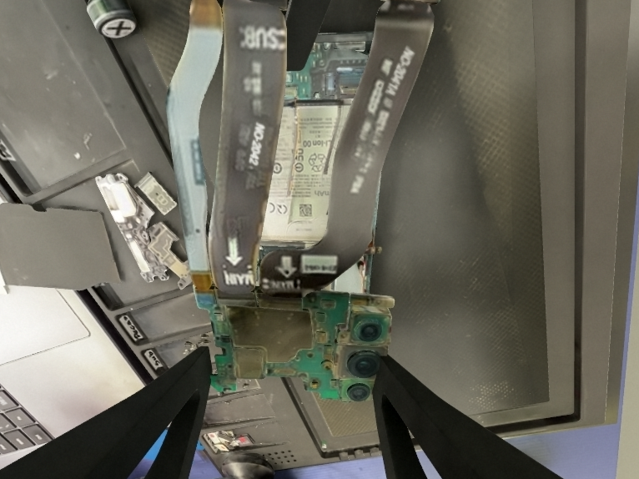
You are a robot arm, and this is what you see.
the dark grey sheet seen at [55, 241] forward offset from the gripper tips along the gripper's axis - 8.3 centimeters.
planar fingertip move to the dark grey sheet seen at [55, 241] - Left: 14.0 centimeters, up: 1.4 centimeters.
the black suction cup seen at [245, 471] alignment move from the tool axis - Left: 4.2 centimeters, down: 17.4 centimeters.
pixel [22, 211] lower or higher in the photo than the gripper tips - Higher.
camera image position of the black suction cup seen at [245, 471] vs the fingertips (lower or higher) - Lower.
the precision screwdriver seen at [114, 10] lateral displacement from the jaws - Left: 6.9 centimeters.
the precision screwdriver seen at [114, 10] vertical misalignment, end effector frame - Up: 11.4 centimeters.
